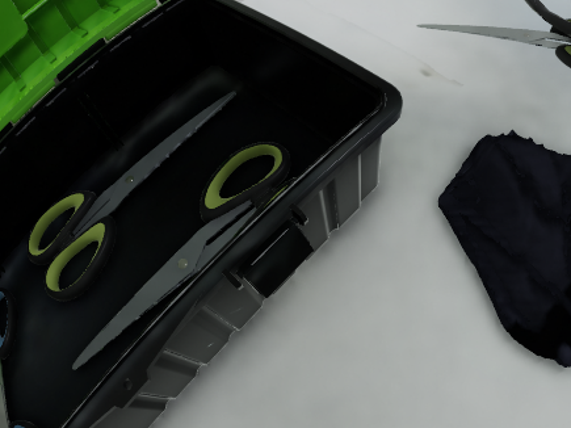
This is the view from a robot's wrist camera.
(1) how far away is the green handled scissors located at (x=95, y=221) from the camera in this shot
Use mm.
Solution: The green handled scissors located at (x=95, y=221) are at a depth of 287 mm.
(2) distance camera the point at (x=63, y=210)
Use mm.
Solution: From the look of it, the point at (x=63, y=210) is 304 mm from the camera.
(3) camera to the point at (x=265, y=104) distance pls
Use mm.
Solution: The distance from the camera to the point at (x=265, y=104) is 316 mm.
(4) How distant is the green handled scissors located at (x=95, y=221) from the point at (x=394, y=41), in mm?
Solution: Measured point to point, the point at (x=394, y=41) and the green handled scissors located at (x=95, y=221) are 277 mm apart.
